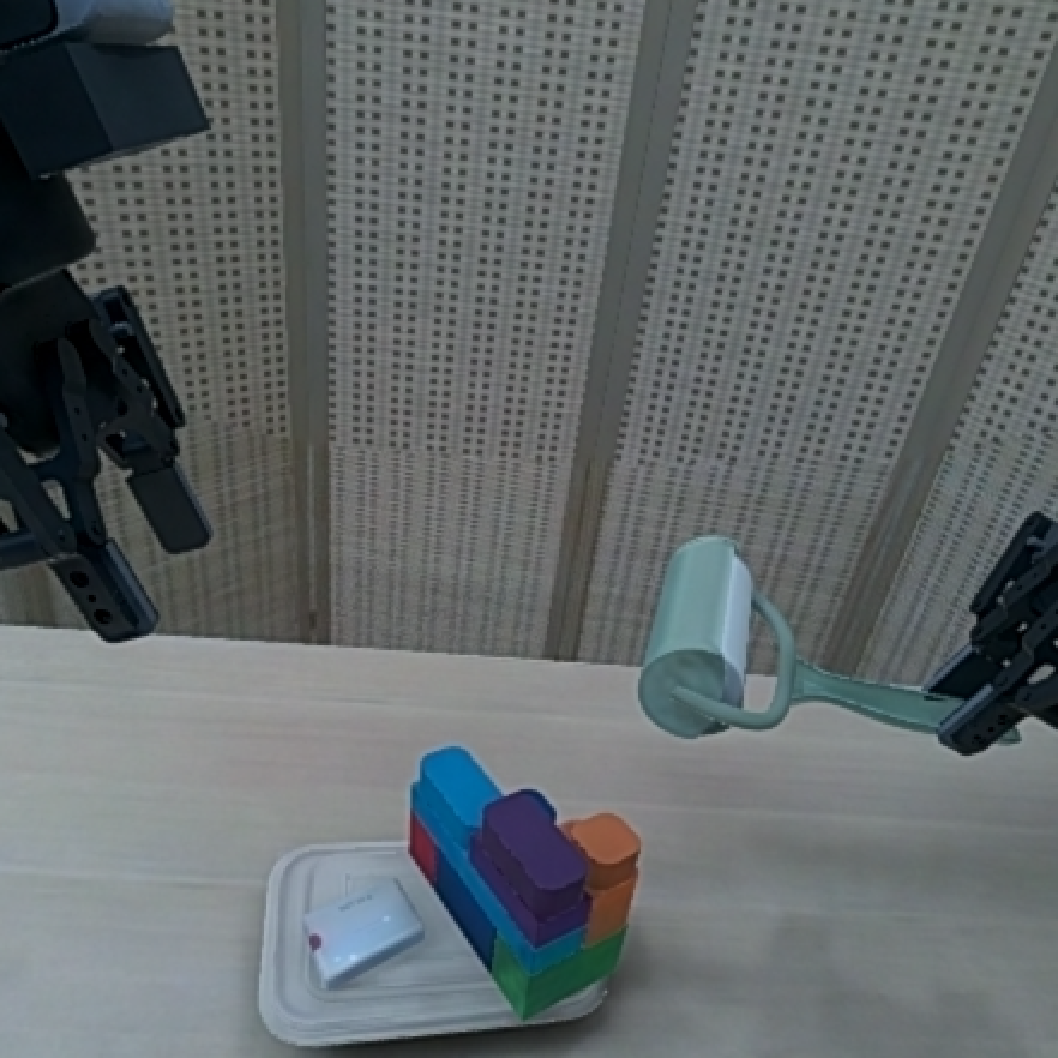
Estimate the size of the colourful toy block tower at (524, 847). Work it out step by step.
Physical size: about 14.5 cm
Edges: (457, 746), (609, 973)
Apparent size = sqrt((609 - 457)^2 + (973 - 746)^2) = 273 px
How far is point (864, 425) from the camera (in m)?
1.35
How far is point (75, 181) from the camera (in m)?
1.10
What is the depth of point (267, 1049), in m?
0.48
